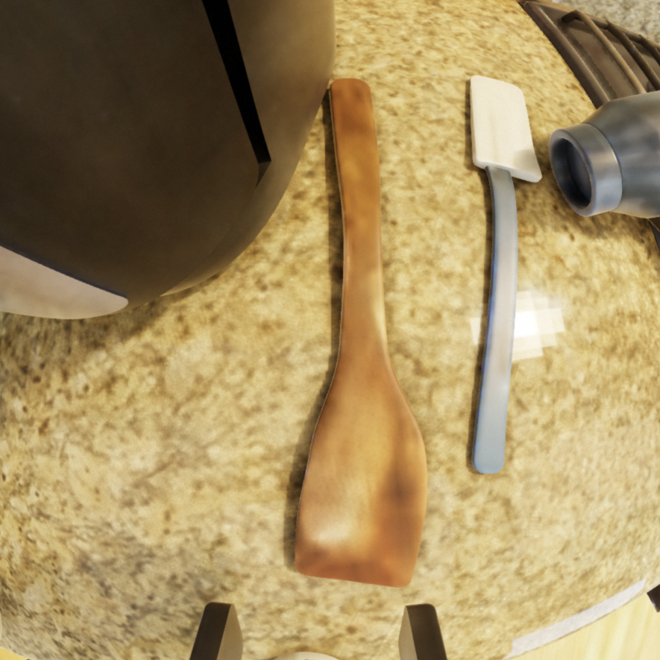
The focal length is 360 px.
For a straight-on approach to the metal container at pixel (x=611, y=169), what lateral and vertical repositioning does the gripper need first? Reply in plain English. Needs 15.7cm right and 16.1cm up to point at the metal container.
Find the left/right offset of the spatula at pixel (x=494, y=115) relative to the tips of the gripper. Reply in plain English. Probably 11.5cm right.
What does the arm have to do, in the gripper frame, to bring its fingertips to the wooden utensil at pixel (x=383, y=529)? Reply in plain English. The TCP reaches the wooden utensil at pixel (x=383, y=529) after a tool-frame translation of 3.0cm right, 3.5cm down and 8.7cm forward.
